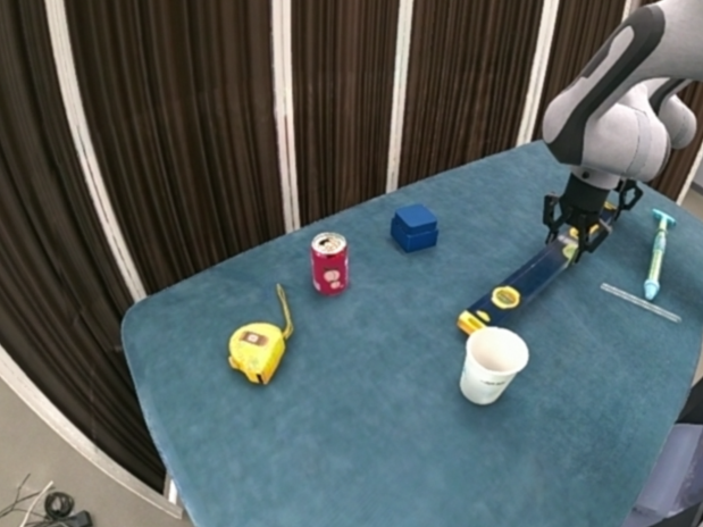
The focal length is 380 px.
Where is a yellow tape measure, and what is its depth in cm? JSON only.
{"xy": [247, 342], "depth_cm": 46.0}
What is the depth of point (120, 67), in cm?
54.1
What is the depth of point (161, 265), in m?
0.854
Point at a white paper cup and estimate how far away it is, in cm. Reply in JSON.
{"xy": [504, 356], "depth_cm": 45.6}
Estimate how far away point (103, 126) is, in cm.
58.4
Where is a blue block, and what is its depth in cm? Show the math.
Location: (417, 222)
Edge pixels: (409, 205), (418, 250)
Apparent size = sqrt((418 - 409)**2 + (250 - 205)**2) = 46 px
True size ~ 8.2 cm
Distance = focal length * true size / apparent size = 380 * 8.2 / 46 = 67.7 cm
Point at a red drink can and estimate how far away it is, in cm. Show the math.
Location: (327, 272)
Edge pixels: (329, 232), (329, 295)
Apparent size = 295 - 232 = 63 px
True size ~ 9.3 cm
Distance = focal length * true size / apparent size = 380 * 9.3 / 63 = 56.1 cm
